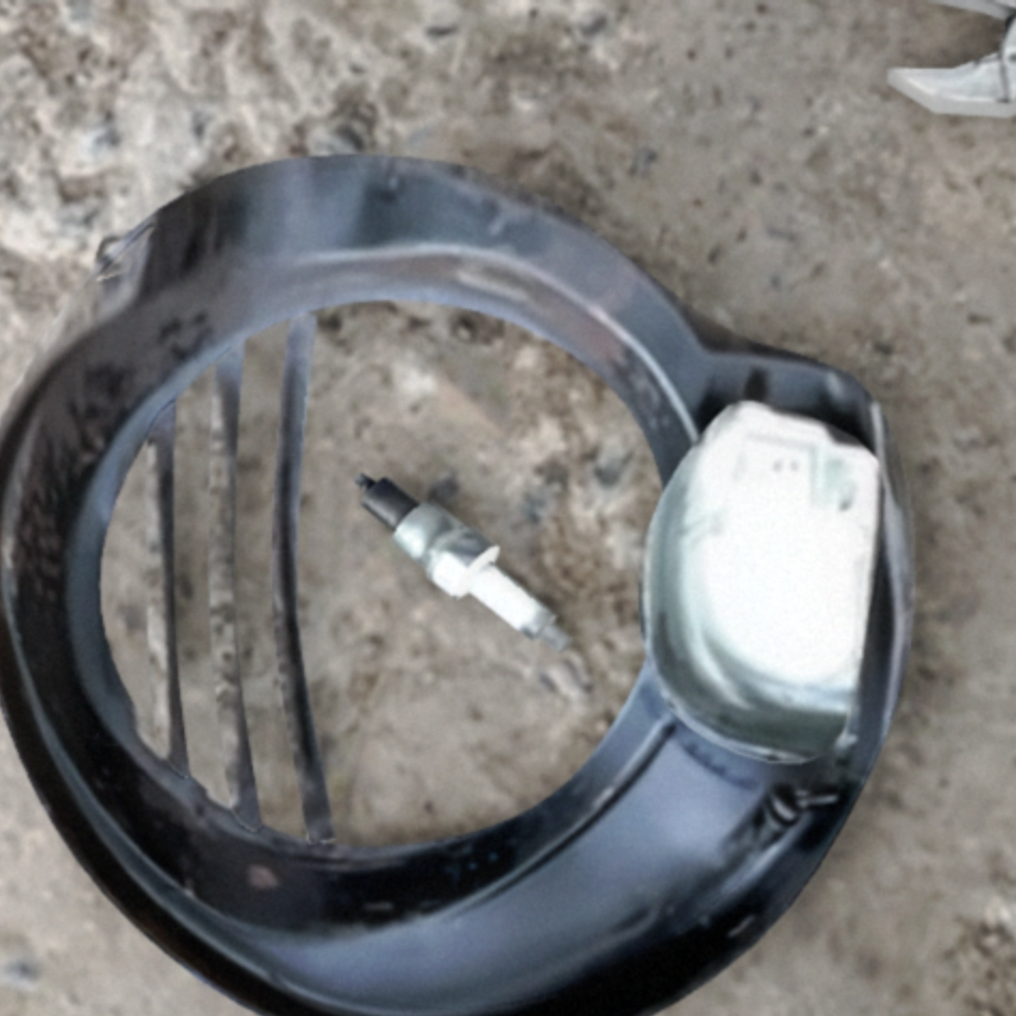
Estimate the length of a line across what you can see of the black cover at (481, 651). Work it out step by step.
Physical size ≈ 27.9 cm
Edge pixels: (16, 383), (827, 851)
Size in pixels = √((827 − 16)² + (851 − 383)²) = 936 px
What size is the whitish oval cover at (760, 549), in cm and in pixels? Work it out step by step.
Physical size ≈ 10.3 cm
Edge pixels: (729, 749), (783, 409)
Size in pixels = √((783 − 729)² + (749 − 409)²) = 344 px
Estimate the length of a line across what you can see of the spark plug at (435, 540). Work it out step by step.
Physical size ≈ 8.7 cm
Edge pixels: (355, 476), (567, 646)
Size in pixels = √((567 − 355)² + (646 − 476)²) = 272 px
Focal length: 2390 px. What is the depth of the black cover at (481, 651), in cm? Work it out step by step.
Depth = focal length × physical size ÷ size in pixels = 2390 × 27.9 ÷ 936 = 71.2 cm
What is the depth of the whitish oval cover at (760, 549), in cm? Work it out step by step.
Depth = focal length × physical size ÷ size in pixels = 2390 × 10.3 ÷ 344 = 71.6 cm
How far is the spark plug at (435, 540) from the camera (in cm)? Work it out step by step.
Depth = focal length × physical size ÷ size in pixels = 2390 × 8.7 ÷ 272 = 76.4 cm
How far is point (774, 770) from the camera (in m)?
0.71
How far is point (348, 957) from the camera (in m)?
0.71
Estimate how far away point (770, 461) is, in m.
0.71
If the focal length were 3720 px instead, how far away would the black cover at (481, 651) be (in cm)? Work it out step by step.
Depth = focal length × physical size ÷ size in pixels = 3720 × 27.9 ÷ 936 = 110.9 cm
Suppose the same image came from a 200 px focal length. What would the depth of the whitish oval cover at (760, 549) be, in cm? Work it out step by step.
Depth = focal length × physical size ÷ size in pixels = 200 × 10.3 ÷ 344 = 6.0 cm
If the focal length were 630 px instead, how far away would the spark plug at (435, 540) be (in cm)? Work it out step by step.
Depth = focal length × physical size ÷ size in pixels = 630 × 8.7 ÷ 272 = 20.2 cm
